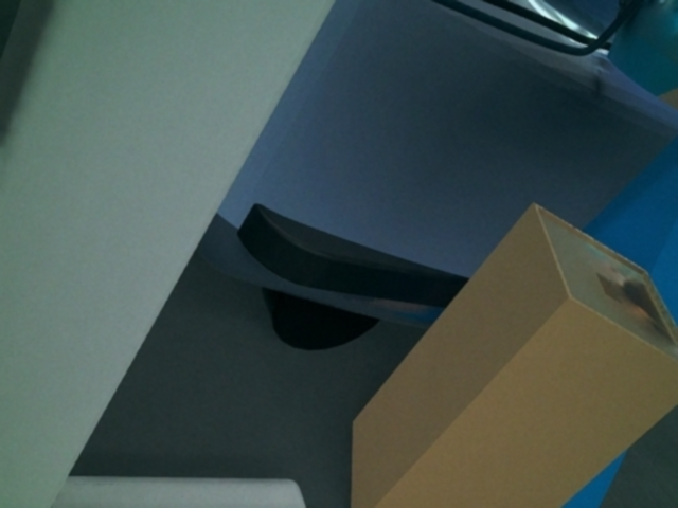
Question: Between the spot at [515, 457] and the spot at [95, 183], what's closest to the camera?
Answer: The spot at [95, 183].

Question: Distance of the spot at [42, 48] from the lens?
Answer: 8.9 inches.

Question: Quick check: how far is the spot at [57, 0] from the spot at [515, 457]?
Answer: 16.8 inches.

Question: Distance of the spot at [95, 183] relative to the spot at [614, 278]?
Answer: 15.5 inches.

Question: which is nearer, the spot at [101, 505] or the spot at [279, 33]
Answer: The spot at [279, 33].

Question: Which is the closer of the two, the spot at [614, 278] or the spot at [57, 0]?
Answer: The spot at [57, 0].

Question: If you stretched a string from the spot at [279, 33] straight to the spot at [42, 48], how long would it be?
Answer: 2.8 inches.

